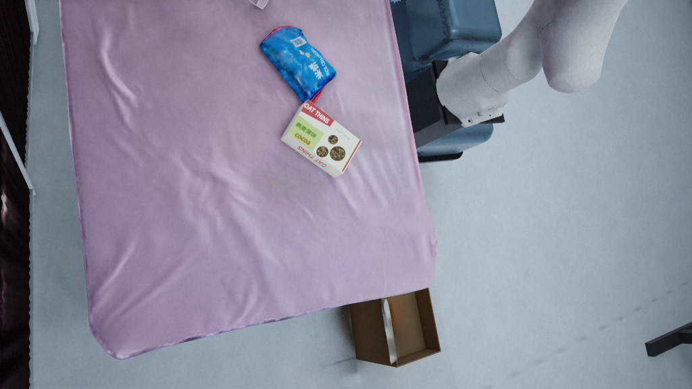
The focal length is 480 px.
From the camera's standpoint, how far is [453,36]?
4.189 ft

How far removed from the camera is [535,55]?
1.047m

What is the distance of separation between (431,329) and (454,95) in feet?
2.822

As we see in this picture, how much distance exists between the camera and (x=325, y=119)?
1.009 metres

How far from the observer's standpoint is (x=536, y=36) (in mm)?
1012

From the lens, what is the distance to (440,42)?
1.307 metres

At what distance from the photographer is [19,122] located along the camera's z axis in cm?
123.6

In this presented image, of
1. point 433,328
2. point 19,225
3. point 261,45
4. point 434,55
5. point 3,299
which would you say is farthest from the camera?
point 433,328

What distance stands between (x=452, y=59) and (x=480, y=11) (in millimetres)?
186

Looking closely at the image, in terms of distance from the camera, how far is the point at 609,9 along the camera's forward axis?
2.663 feet

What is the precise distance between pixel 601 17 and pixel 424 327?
1.180m

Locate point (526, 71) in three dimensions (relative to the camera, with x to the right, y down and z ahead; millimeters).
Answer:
(392, -268, 1051)

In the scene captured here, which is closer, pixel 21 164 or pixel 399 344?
pixel 21 164

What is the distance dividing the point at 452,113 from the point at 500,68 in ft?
0.624

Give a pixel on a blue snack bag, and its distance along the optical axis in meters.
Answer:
(289, 61), 1.011 meters

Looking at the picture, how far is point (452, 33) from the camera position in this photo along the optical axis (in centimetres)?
127.2

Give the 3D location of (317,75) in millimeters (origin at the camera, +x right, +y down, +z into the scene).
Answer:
(-60, -255, 1033)

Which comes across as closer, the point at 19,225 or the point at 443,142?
the point at 19,225
